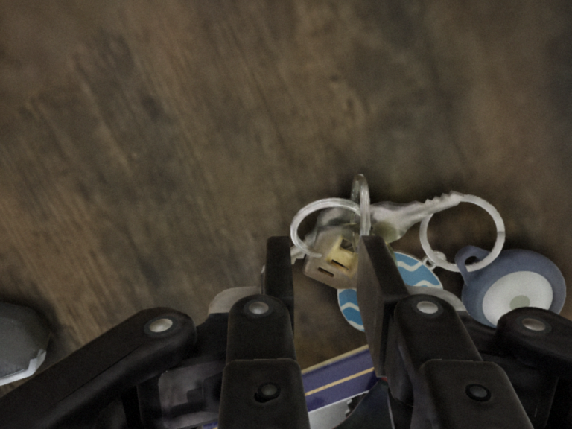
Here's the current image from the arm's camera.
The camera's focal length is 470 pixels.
Question: which direction should the robot hand go, and how much, to face the point at (166,109) straight on
Give it in cm. Reply in plain English.
Answer: The lateral and vertical move bringing the gripper in line with the point at (166,109) is 5.6 cm to the left and 3.9 cm up.

Question: Am I supposed to move up or down in my camera frame to point at the point at (314,422)? Reply in plain English.
Answer: To point straight at the point at (314,422), the robot's hand shifts in its camera picture down.

Question: Along the approach axis only, how far from the fingertips to the keys seen at (348,227) in cm? Reply in plain English.
Answer: The forward offset of the keys seen at (348,227) from the gripper's fingertips along the gripper's pointing direction is 3.9 cm.

Question: how far in front of the tool tip is the point at (314,422), along the approach
Give it in cm. Reply in plain English.
Answer: Along where the gripper points, the separation between its tips and the point at (314,422) is 4.3 cm.

Question: For alignment with the keys seen at (348,227), what lateral step should the arm take in cm? Reply in plain English.
Answer: Measured sideways from the fingers, the position of the keys seen at (348,227) is 1.2 cm to the right.

Question: How should the jaws travel relative to themselves to get to the point at (142,20) in cm? Reply in plain English.
Answer: For the jaws to reach the point at (142,20), they need to travel 6.2 cm to the left, 7.0 cm up and 5.2 cm forward.

Question: How far should I advance the hand so its fingertips are level with the point at (166,109) in cm? Reply in plain English.
Answer: The remaining forward travel before the fingers are even with the point at (166,109) is 5.1 cm.

